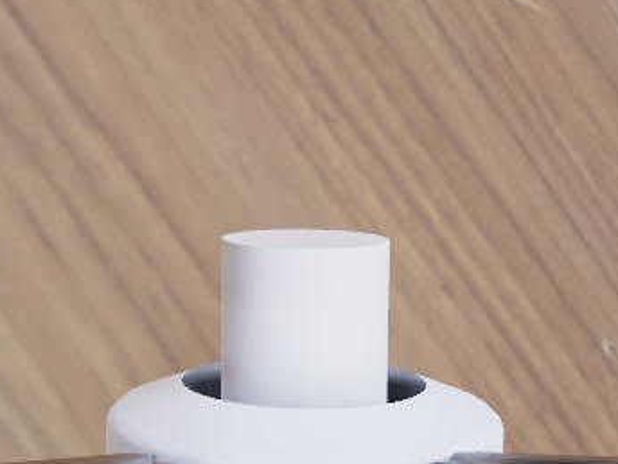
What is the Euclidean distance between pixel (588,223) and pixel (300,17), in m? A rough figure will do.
Estimated: 0.07 metres.
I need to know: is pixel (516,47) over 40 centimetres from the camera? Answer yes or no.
No.
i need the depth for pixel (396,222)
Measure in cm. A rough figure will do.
Close to 22 centimetres.
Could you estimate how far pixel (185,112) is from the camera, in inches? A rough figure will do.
That's 8 inches.
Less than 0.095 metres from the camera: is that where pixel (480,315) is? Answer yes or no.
No.
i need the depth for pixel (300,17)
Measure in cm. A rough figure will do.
Roughly 21 centimetres from the viewpoint.
